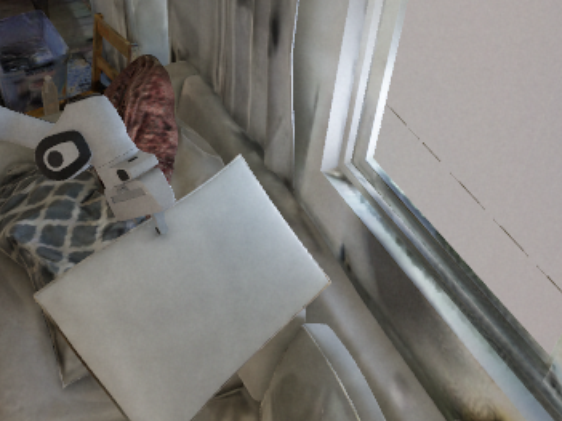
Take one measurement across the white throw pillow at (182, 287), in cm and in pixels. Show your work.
Physical size ≈ 32.6 cm
Edge pixels: (136, 225), (240, 367)
Apparent size = √((240 - 136)² + (367 - 225)²) = 176 px
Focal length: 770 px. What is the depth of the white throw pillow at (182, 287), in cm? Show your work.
Depth = focal length × physical size / apparent size = 770 × 32.6 / 176 = 142.6 cm
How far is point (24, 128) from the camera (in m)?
1.530
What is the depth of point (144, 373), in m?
1.323
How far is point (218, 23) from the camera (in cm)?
242.2
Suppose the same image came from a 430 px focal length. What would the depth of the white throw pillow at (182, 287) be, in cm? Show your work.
Depth = focal length × physical size / apparent size = 430 × 32.6 / 176 = 79.6 cm
